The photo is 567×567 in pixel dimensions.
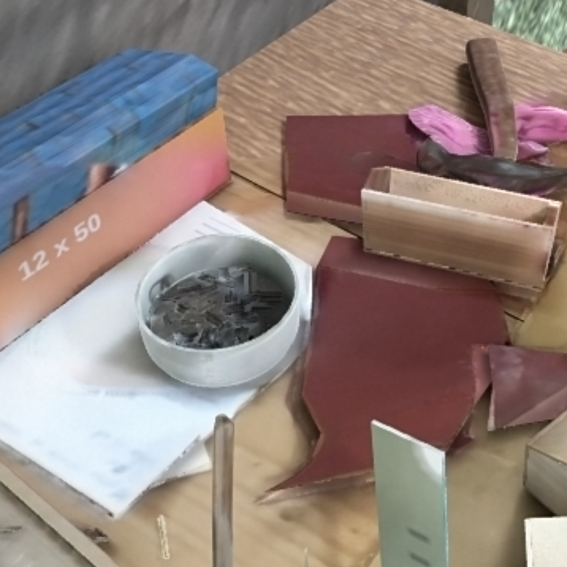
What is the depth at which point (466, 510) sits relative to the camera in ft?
1.56

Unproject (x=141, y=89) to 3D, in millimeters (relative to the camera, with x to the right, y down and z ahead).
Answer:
(-90, -124, 577)

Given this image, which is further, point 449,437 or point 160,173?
point 160,173

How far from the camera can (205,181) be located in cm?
64.8

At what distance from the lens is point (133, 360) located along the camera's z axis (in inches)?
22.07

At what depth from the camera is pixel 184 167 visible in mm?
623

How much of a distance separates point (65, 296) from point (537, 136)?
0.37 m

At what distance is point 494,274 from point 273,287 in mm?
144

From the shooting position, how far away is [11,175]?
0.53m

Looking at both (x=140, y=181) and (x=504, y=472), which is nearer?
(x=504, y=472)

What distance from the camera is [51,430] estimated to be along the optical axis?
53.1 centimetres

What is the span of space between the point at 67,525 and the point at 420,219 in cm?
26.4

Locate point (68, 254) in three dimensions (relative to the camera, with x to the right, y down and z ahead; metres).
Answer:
(-0.132, -0.019, 0.580)

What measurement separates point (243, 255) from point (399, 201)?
0.11m

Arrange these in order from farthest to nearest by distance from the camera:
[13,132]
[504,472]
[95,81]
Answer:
[95,81]
[13,132]
[504,472]

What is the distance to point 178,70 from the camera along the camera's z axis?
1.937 feet

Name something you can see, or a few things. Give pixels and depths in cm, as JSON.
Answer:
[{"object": "cardboard box", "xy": [79, 208], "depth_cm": 56.7}, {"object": "dark red sandpaper sheet", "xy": [433, 358], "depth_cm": 53.9}, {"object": "ruler", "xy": [404, 463], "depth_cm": 28.2}]

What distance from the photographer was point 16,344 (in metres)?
0.57
